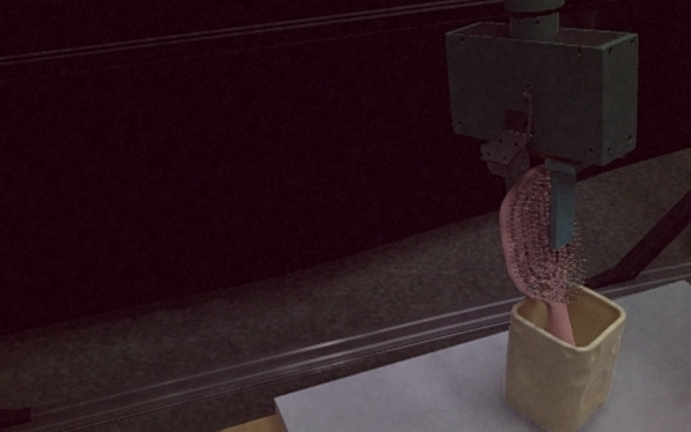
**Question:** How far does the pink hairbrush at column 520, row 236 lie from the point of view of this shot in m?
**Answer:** Looks like 0.67 m.

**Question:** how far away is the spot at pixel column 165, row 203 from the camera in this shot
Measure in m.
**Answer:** Approximately 1.64 m.

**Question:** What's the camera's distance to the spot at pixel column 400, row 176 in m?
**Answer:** 1.86 m or so.

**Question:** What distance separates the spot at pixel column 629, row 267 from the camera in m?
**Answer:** It's about 1.85 m away.

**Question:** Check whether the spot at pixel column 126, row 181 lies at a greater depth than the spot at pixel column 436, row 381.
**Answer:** yes

